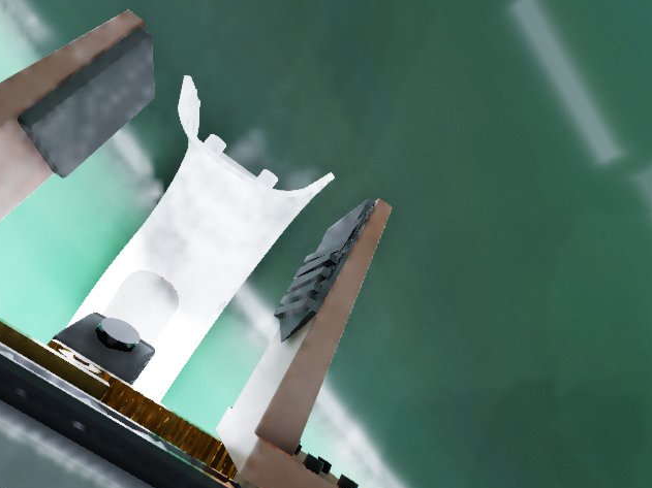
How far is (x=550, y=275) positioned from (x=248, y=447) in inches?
6.03

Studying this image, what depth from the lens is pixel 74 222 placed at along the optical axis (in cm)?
14.7

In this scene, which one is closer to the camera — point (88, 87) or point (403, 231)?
point (88, 87)

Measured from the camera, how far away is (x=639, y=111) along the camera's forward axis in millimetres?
152

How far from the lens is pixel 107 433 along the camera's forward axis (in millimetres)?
59

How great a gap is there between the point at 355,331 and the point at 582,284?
0.104m

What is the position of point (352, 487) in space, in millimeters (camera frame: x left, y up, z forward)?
(-4, -44, 68)

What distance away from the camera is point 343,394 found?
0.173 metres

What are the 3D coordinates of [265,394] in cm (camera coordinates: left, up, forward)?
(1.3, -3.1, 7.6)

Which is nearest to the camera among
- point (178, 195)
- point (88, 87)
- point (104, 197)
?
point (88, 87)

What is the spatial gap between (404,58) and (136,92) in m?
0.103

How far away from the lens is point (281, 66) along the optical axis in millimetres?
138

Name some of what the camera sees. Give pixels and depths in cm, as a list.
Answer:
- white curved shell (227, 222): 11.5 cm

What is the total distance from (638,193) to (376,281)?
118 mm

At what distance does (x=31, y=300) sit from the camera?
15.3cm

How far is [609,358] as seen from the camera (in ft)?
0.580

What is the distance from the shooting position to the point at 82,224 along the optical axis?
147 millimetres

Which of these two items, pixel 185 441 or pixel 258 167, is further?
pixel 258 167
